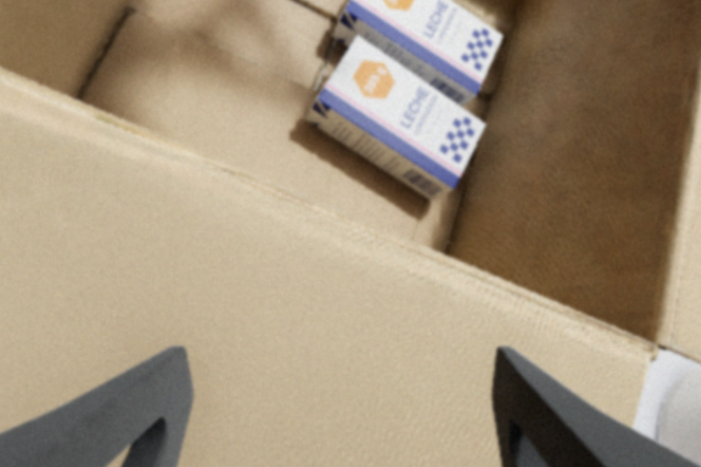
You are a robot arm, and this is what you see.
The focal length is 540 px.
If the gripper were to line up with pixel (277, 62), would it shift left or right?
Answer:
left
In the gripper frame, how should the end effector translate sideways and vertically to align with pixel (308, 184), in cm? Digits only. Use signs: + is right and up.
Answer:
(-4.3, -6.5)
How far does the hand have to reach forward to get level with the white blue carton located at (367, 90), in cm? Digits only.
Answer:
29.3
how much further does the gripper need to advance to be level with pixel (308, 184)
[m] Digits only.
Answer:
0.278
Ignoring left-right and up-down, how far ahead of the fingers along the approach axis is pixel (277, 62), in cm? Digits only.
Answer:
32.9
